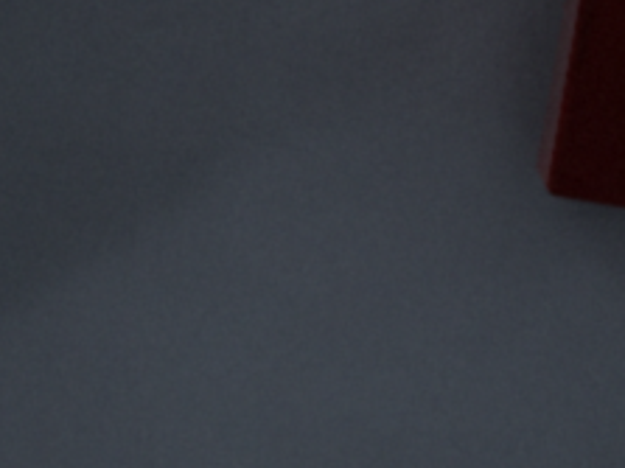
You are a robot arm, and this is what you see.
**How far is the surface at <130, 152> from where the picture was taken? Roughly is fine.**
10 inches

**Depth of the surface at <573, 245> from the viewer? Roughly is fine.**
10 inches

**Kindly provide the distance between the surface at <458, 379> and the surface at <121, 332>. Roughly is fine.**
2 inches

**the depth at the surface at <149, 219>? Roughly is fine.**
10 inches

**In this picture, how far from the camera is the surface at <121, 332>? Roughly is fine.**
10 inches

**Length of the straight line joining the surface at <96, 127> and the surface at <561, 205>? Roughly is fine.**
3 inches

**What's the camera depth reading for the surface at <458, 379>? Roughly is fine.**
10 inches

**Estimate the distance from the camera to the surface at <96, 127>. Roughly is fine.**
10 inches

